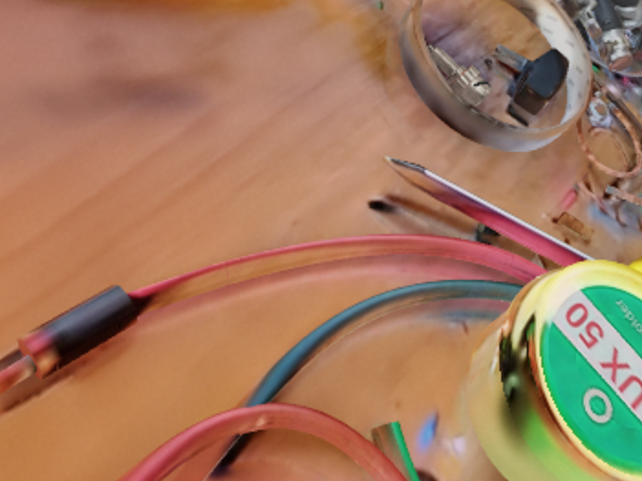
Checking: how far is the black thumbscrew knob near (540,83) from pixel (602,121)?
It comes to 0.041 metres.
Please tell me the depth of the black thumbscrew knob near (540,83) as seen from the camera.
About 0.342 metres.
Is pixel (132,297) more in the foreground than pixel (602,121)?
yes
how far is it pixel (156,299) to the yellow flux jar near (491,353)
Best guess: 0.106 metres.
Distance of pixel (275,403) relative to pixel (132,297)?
Roughly 0.052 metres in a straight line.
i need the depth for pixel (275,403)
Approximately 0.256 metres.
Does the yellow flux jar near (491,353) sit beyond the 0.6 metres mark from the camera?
no
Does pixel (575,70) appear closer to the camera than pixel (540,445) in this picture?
no
